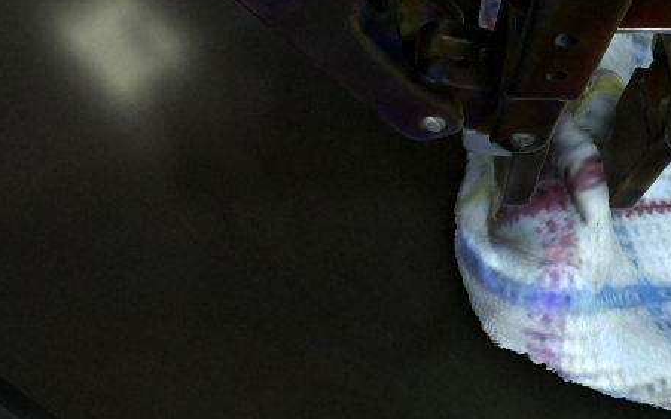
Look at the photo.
Between the point at <542, 303> and the point at <270, 176>, what's closest to the camera? Answer: point at <542, 303>
Quick one: depth of the point at <67, 137> in centimeters? No need to be exact. Just the number. Answer: 21
how far is the point at <255, 67> from the point at <665, 156> in real life
[centimeters] No need to be exact. Just the number. Answer: 14
The point at <572, 186> nearer to the lens than the point at <255, 67>? (yes/no) Answer: Yes.
Which one is closer to the lens, the point at <665, 156> or the point at <104, 115>, in this image? Answer: point at <665, 156>
